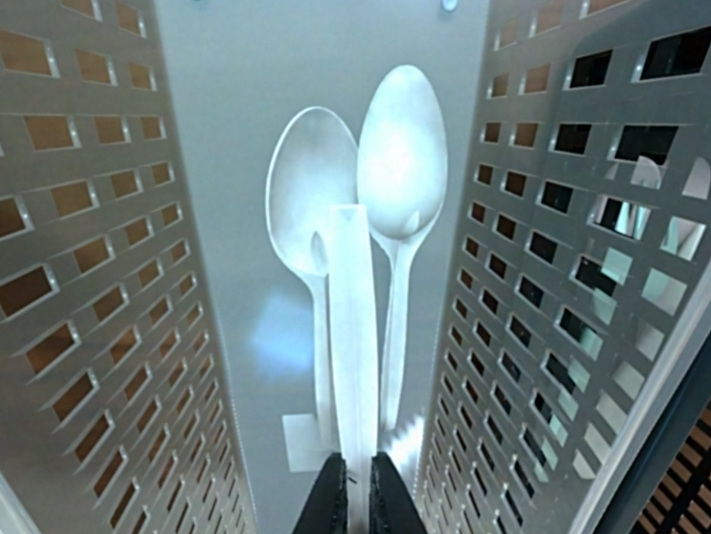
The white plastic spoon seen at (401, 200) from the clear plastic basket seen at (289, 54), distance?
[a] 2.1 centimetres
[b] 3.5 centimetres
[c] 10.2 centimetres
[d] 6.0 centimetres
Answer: [d]
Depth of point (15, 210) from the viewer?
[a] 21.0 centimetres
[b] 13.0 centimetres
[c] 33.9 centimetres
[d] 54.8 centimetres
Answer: [b]
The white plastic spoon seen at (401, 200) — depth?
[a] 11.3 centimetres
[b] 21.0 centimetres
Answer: [a]
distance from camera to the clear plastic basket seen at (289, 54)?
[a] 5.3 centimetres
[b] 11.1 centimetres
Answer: [b]
